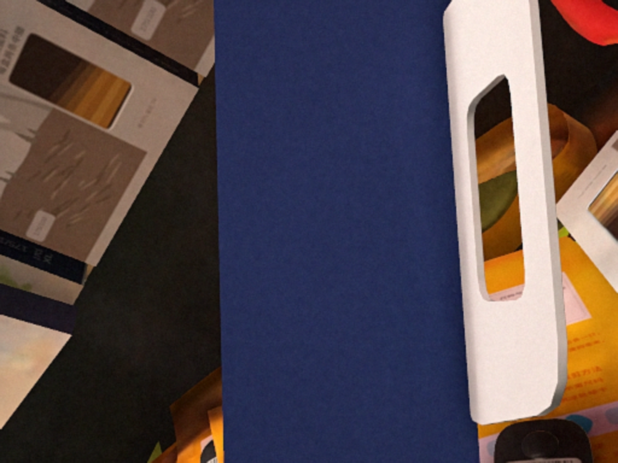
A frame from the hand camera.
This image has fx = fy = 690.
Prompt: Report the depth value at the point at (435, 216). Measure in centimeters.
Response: about 8.9 cm

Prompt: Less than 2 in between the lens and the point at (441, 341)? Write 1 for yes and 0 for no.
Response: 0

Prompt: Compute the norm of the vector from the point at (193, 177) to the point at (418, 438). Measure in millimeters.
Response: about 536 mm

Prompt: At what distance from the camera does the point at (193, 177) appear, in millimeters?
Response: about 604 mm

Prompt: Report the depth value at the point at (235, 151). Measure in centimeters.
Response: about 9.1 cm

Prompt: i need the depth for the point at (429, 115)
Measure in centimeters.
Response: about 9.1 cm

